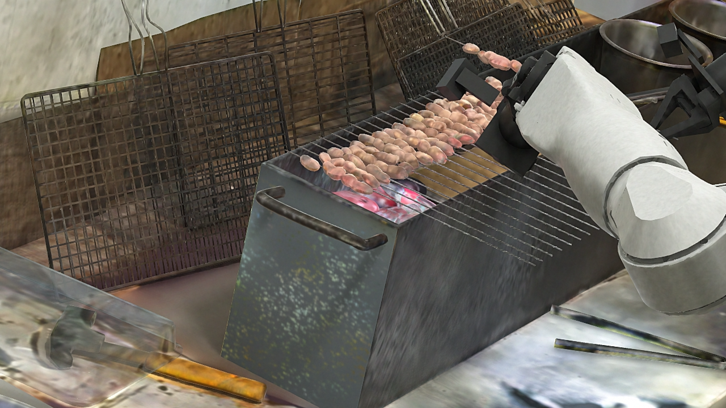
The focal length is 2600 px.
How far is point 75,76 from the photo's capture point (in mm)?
3217

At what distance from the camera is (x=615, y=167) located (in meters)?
2.476

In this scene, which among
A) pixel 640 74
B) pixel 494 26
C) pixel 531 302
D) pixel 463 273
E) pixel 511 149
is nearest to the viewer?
pixel 511 149

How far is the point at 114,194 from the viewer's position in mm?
3140

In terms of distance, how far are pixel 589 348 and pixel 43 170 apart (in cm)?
72.4

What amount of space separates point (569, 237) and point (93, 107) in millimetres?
627

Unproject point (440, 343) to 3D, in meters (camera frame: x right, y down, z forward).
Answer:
(0.093, 0.166, 3.095)

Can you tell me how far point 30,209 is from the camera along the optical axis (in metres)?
3.191

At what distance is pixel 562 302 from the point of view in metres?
3.378

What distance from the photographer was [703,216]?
2.336m

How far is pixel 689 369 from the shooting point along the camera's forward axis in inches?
129.47

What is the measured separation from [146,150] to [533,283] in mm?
516

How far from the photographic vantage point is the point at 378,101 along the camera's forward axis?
3866 millimetres

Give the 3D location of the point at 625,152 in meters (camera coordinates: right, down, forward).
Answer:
(0.252, -0.050, 2.483)

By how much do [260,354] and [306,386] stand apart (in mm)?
69

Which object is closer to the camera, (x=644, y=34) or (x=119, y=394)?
(x=119, y=394)

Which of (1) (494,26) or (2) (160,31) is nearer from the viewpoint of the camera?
(2) (160,31)
